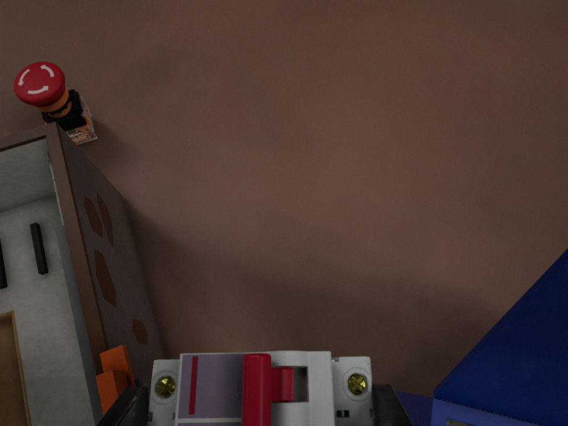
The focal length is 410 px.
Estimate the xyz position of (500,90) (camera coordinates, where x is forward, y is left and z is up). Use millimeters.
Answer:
(427, -223, 126)

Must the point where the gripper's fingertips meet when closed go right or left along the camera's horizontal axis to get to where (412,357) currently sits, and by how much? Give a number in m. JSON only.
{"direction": "right", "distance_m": 0.111}

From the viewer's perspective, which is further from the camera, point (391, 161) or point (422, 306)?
point (391, 161)

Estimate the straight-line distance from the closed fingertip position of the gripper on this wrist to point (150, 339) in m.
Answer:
0.175

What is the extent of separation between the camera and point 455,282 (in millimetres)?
356

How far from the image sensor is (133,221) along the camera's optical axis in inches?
14.62

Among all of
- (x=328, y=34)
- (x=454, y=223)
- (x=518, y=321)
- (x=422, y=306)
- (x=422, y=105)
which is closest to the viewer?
(x=518, y=321)

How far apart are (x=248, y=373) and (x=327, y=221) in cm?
27.2

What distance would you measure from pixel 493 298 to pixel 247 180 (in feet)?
0.782

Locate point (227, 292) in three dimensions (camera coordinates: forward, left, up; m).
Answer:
(0.350, 0.048, -0.067)

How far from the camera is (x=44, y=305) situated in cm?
29.5

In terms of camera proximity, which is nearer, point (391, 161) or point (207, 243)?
point (207, 243)

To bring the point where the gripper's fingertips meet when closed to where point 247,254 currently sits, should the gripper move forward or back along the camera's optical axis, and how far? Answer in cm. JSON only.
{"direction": "forward", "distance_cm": 20.6}

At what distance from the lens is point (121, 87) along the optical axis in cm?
42.1

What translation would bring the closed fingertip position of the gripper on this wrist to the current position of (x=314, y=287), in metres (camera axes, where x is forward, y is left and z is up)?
(0.197, -0.034, 0.008)

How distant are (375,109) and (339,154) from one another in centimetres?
6.4

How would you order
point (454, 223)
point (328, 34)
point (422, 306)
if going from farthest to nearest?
point (328, 34), point (454, 223), point (422, 306)

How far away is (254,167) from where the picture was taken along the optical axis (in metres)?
0.392

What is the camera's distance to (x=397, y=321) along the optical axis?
1.129ft

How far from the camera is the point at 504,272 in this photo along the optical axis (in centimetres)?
36.0

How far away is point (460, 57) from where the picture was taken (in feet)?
1.448

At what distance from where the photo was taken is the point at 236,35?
44.7 centimetres

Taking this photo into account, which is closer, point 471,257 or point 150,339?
point 150,339

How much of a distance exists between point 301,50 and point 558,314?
1.212ft

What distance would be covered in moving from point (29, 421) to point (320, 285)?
22.6 centimetres

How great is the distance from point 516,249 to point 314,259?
0.591 feet

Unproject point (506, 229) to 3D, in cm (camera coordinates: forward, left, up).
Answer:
(37.4, -20.0, -1.5)
